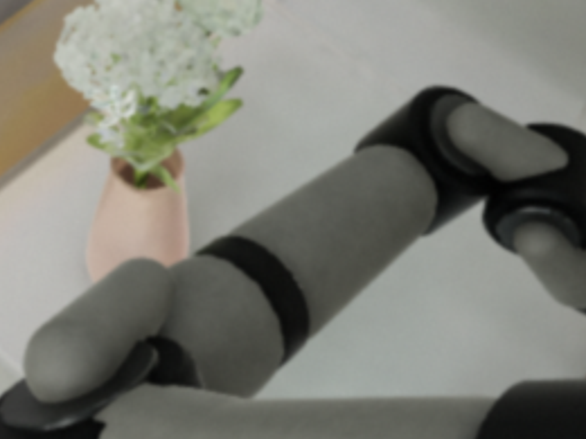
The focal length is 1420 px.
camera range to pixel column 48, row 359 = 0.515 m
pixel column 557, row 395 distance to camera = 0.387 m
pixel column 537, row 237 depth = 0.727 m
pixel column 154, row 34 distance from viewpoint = 0.736 m
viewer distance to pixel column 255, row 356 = 0.609 m
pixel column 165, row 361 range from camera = 0.533 m
